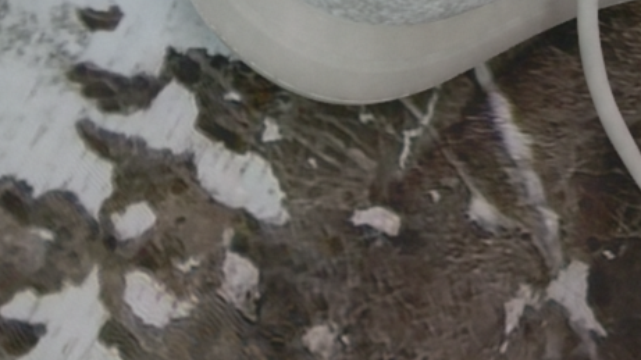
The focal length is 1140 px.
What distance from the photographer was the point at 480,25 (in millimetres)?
242

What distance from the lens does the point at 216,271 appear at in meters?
0.240

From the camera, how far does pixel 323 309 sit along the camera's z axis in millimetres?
244

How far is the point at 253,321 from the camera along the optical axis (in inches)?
9.43

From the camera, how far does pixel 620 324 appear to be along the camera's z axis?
0.263 m

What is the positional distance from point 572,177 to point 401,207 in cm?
4.3

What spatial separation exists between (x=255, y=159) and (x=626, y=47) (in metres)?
0.099

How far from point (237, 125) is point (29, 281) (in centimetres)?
5.6

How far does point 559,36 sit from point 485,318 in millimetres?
73

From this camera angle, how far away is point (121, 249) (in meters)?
0.236

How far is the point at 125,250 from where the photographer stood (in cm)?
23.6

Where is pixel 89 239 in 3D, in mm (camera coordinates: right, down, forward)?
(-48, 12, 235)

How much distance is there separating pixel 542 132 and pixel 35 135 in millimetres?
117

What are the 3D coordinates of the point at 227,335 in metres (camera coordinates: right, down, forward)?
(-0.020, 0.033, 0.237)

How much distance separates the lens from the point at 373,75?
9.39 inches

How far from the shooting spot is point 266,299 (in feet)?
0.793

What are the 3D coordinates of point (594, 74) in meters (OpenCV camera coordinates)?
(0.057, -0.022, 0.244)
